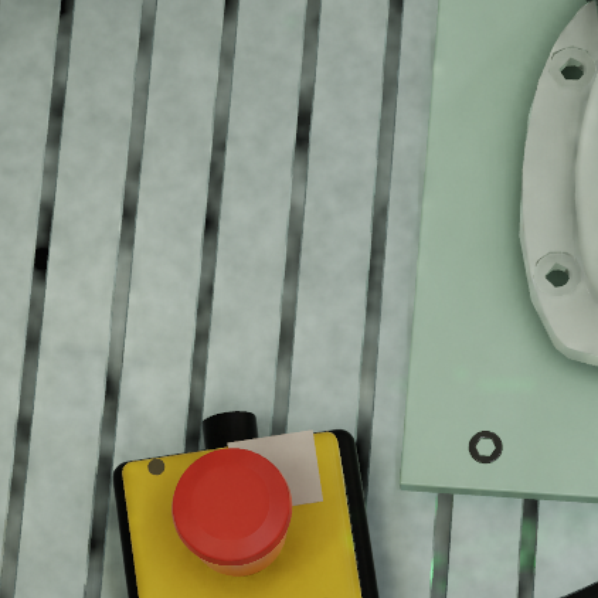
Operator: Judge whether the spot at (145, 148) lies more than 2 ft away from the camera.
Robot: yes
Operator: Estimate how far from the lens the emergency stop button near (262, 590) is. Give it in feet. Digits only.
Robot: 4.3
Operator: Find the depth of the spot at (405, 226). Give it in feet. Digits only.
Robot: 4.6
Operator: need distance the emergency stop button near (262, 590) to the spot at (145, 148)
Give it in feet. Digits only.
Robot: 0.6
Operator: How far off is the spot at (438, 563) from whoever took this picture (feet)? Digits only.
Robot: 4.5
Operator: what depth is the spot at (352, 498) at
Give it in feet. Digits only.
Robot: 4.4
